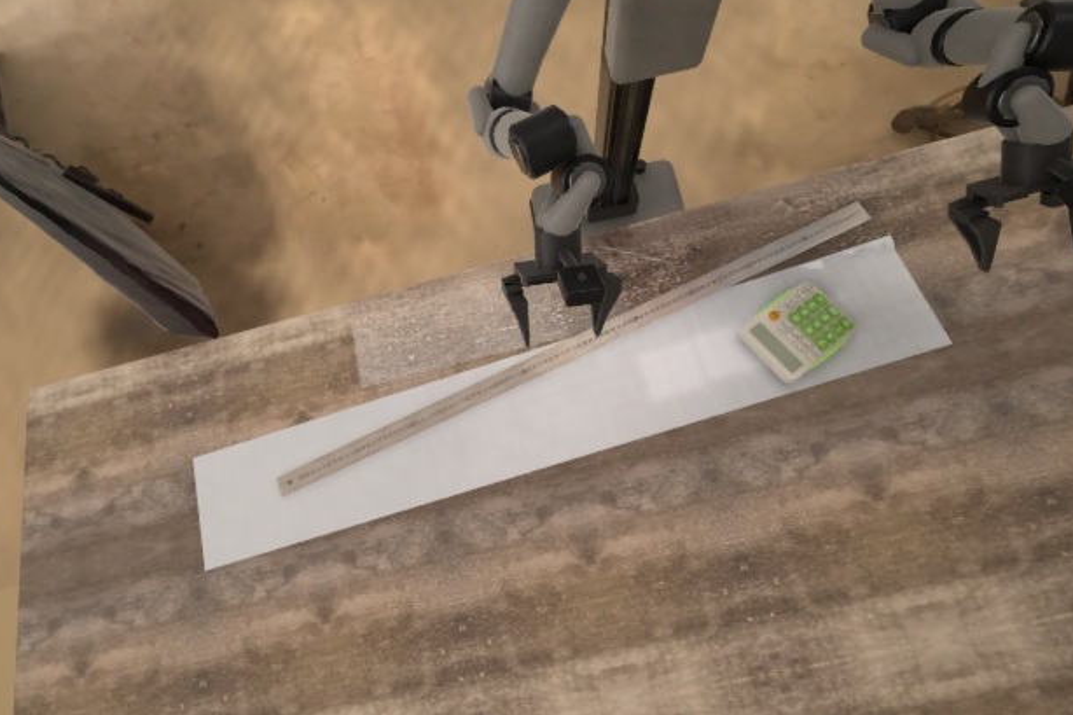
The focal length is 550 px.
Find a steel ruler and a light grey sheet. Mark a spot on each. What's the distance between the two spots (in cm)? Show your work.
Steel ruler: at (561, 357), depth ≈ 88.6 cm
Light grey sheet: at (565, 415), depth ≈ 86.1 cm
Difference in the image plane ≈ 9.0 cm
Depth difference = 88.6 − 86.1 = 2.5 cm
Total distance = √(difference in the image plane² + depth difference²) = √(9.0² + 2.5²) = 9.3 cm
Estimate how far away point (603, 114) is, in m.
1.328
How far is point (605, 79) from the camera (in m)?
1.238
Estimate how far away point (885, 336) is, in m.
0.823
